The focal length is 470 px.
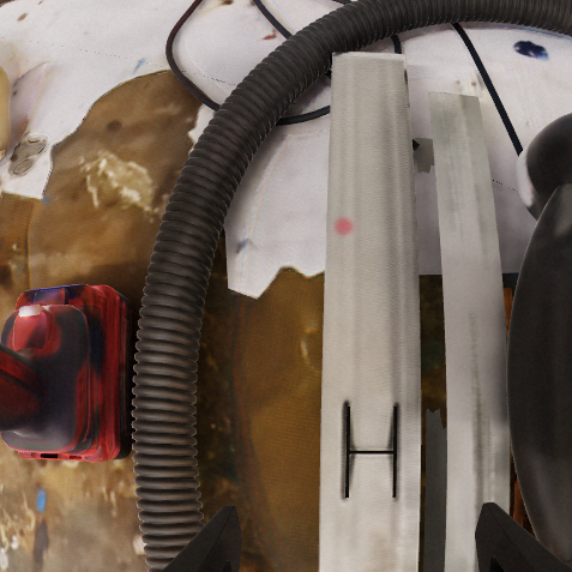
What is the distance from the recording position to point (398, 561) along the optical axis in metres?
0.198

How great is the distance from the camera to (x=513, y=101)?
1.095ft

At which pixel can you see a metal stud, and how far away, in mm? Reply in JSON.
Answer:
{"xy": [367, 143], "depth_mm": 269}

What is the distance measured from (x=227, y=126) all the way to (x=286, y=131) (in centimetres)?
5.8

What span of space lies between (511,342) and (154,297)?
0.199 metres

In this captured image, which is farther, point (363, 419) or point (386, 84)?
point (386, 84)

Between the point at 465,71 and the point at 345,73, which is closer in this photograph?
the point at 345,73

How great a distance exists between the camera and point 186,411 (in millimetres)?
256

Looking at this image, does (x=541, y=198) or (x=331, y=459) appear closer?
(x=331, y=459)

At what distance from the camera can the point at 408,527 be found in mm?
203

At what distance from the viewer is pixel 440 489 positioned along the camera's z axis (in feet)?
0.839

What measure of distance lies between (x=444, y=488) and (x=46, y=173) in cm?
38.8

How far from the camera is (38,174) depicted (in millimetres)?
358

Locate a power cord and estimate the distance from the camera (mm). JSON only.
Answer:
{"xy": [199, 94], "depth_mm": 355}

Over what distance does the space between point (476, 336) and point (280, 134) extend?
20.8 cm

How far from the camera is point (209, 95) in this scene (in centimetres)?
36.1

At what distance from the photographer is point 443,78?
34.6 cm

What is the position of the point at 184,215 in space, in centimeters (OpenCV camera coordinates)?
(-6.3, -4.3, 28.1)

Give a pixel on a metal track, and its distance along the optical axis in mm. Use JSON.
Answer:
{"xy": [474, 468], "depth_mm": 209}

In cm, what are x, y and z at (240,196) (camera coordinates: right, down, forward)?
(-3.3, -6.4, 32.8)
